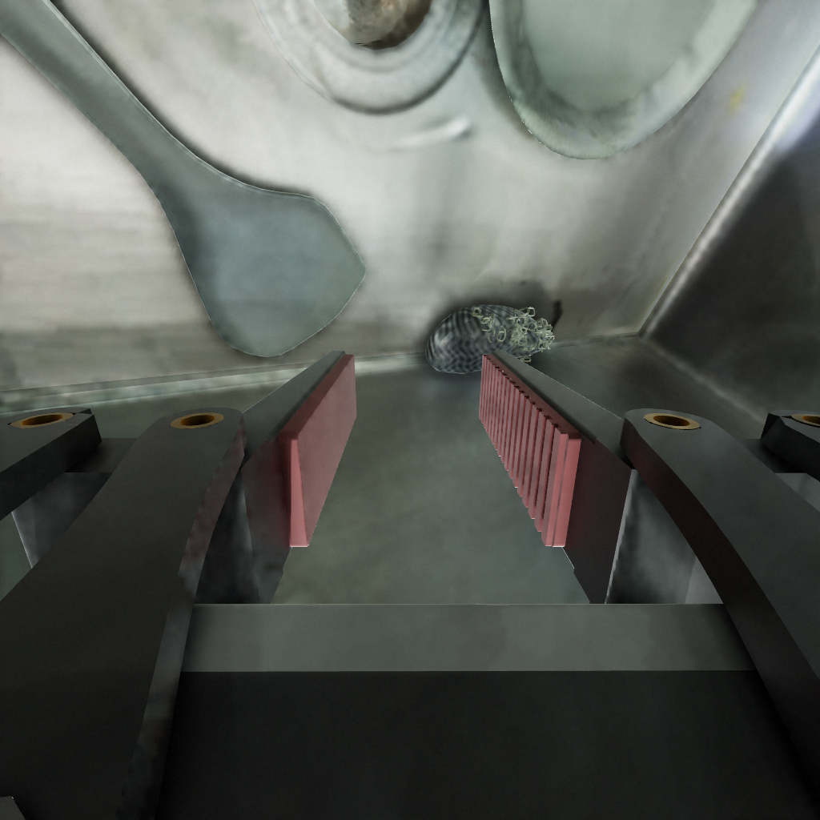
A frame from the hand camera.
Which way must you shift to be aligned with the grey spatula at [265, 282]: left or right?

left

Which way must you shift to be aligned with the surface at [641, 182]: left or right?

right

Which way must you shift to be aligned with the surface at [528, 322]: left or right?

right

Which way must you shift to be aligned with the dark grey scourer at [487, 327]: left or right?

right

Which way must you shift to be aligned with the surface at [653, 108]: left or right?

right

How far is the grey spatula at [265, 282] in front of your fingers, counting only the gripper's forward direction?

around 4.2 inches

